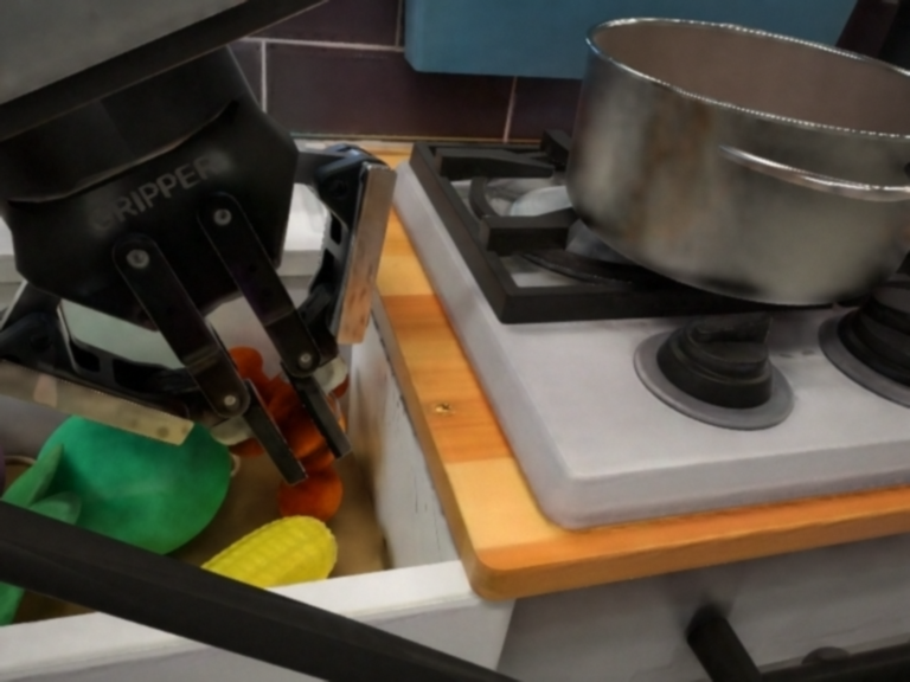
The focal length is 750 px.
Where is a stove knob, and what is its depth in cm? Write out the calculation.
Location: (699, 346)
Opposite edges: (657, 362), (770, 360)
Size in the image = √((770 - 657)² + (362 - 360)²) = 113 px
Physical size ≈ 3.3 cm
Distance from the camera = focal length × physical size / size in the image = 750 × 3.3 / 113 = 21.9 cm
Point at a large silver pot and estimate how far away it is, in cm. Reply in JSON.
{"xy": [743, 140], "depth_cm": 21.0}
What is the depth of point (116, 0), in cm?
11.3
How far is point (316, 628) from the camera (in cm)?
5.6
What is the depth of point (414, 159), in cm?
34.8
